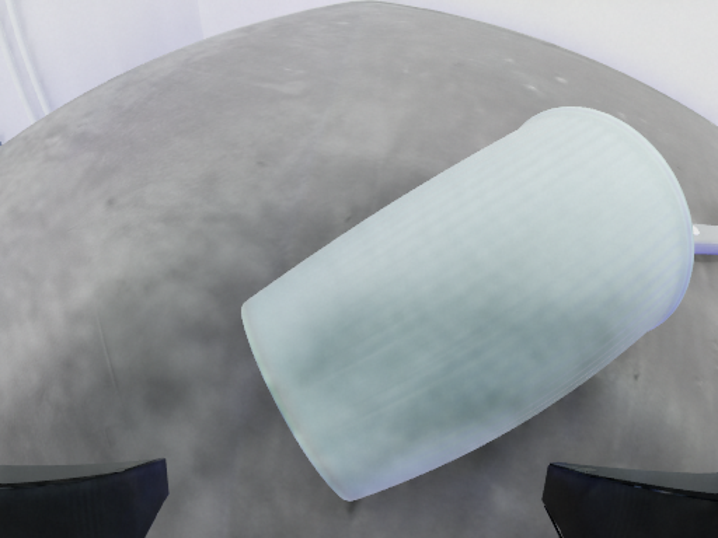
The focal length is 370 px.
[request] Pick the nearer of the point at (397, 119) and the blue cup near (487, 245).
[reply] The blue cup near (487, 245), it seems.
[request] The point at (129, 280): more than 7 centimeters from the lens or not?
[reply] Yes.
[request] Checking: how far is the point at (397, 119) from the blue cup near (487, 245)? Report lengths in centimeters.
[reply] The distance is about 19.4 centimeters.
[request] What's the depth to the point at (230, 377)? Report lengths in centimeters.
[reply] Somewhere near 12.0 centimeters.
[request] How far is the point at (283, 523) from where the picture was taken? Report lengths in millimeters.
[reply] It's roughly 89 millimeters from the lens.
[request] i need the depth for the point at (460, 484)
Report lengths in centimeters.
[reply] Close to 9.7 centimeters.
